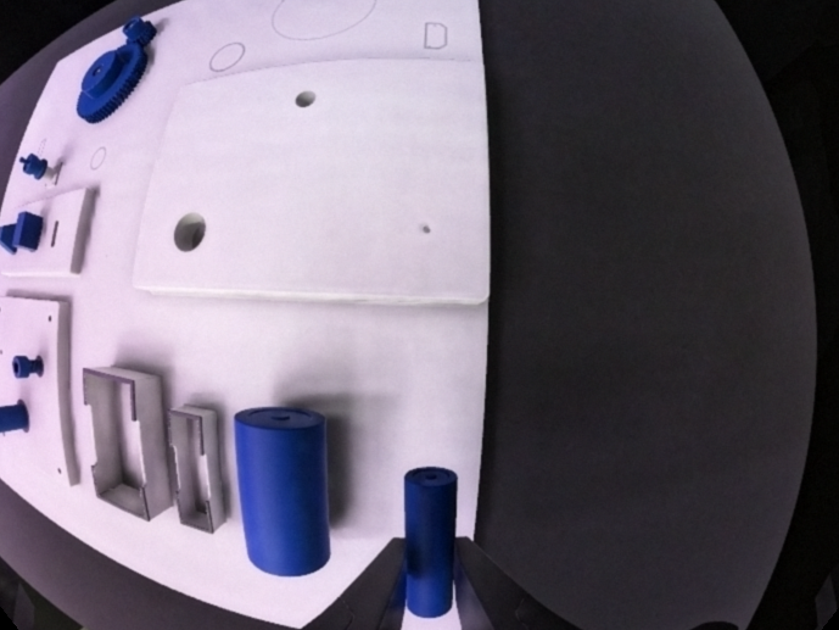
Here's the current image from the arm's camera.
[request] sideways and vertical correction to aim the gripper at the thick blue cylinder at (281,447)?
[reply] 1.7 inches to the left / 1.2 inches up
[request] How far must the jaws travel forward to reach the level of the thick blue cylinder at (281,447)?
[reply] 0.4 inches
